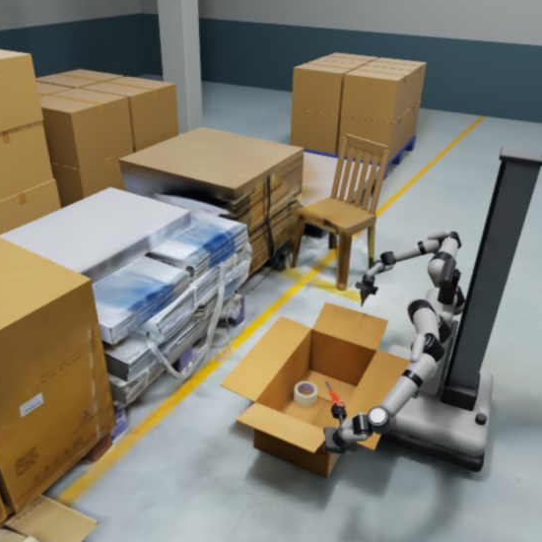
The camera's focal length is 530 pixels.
### What depth does the camera see the translucent plastic wrap strip at (197, 359) at?
2.46 meters

### What depth does the camera see the spot at pixel (29, 313) at?
1.51 meters

### What depth does the camera see the spot at pixel (338, 331) at?
2.42 meters

### What depth does the camera see the brown wooden furniture at (344, 225) at?
3.05 meters

### What depth does the camera see the spot at pixel (94, 359) at?
1.80 meters

